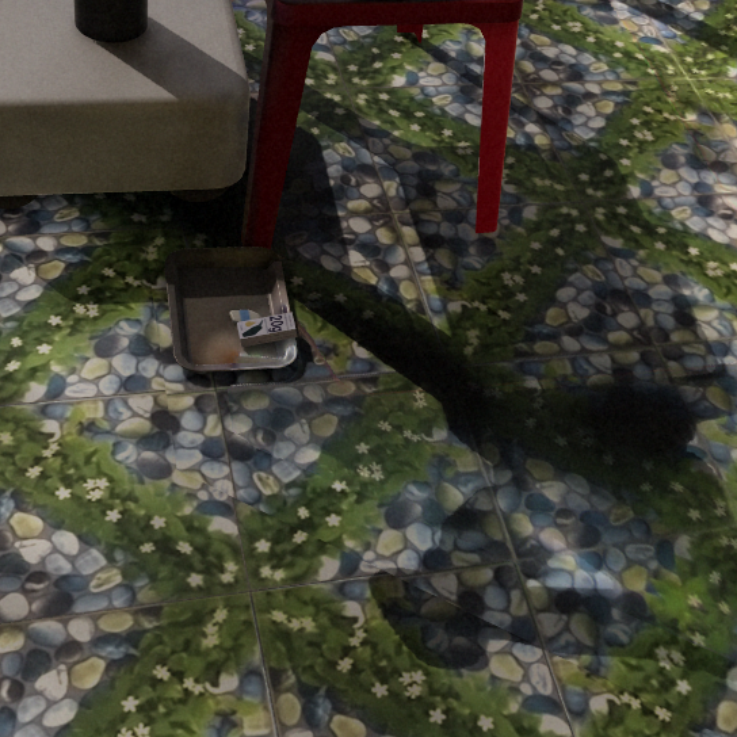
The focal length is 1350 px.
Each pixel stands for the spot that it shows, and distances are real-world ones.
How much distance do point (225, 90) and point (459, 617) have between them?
999mm

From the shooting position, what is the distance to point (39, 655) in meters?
1.86

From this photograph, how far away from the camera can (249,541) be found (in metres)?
2.03

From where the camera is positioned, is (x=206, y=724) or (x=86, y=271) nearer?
(x=206, y=724)

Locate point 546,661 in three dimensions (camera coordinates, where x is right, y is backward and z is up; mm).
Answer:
(256, -1944, -421)

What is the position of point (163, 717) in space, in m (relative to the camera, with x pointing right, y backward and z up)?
(-0.273, -1.821, -0.464)

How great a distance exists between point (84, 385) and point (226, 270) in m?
0.36

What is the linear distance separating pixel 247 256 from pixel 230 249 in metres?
0.03

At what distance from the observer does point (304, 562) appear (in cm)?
201.3

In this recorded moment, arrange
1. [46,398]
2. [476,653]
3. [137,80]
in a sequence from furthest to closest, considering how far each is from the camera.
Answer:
[137,80]
[46,398]
[476,653]

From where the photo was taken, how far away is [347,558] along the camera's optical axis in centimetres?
202.7

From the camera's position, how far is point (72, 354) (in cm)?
224.2

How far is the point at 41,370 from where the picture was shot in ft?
7.25

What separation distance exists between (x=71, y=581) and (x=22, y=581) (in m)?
0.07

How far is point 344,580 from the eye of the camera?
2.00 metres

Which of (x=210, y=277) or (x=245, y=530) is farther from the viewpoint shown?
(x=210, y=277)

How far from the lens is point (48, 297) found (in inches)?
91.49

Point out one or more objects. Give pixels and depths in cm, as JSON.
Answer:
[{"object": "small white box", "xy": [275, 327], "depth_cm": 228.4}, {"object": "metal tray", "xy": [209, 291], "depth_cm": 237.4}]
